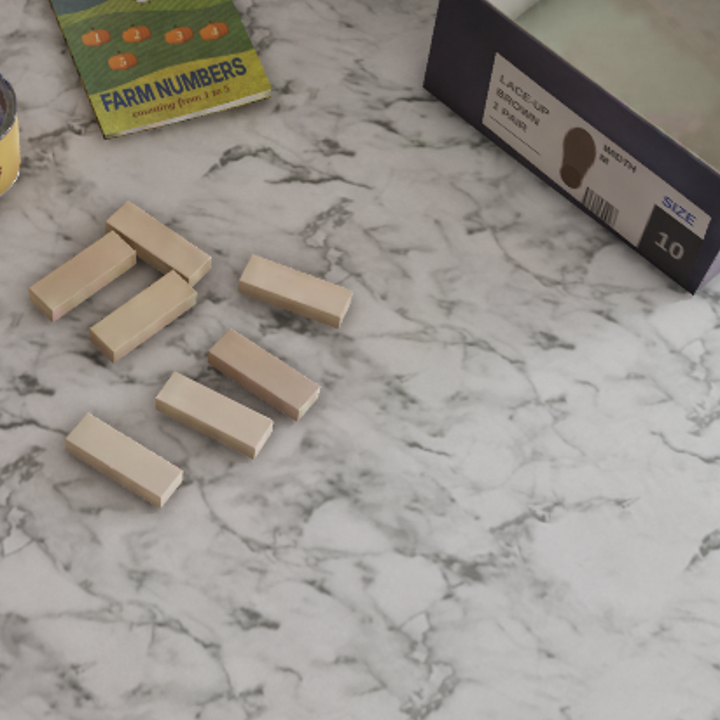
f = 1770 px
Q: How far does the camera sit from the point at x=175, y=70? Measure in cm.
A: 132.0 cm from the camera.
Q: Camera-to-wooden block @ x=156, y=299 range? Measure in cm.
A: Around 120.0 cm.
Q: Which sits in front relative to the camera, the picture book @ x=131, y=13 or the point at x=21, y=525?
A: The point at x=21, y=525 is closer to the camera.
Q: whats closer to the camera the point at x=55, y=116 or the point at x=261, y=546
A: The closer one is the point at x=261, y=546.
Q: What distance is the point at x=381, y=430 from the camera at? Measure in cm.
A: Somewhere near 118.3 cm.
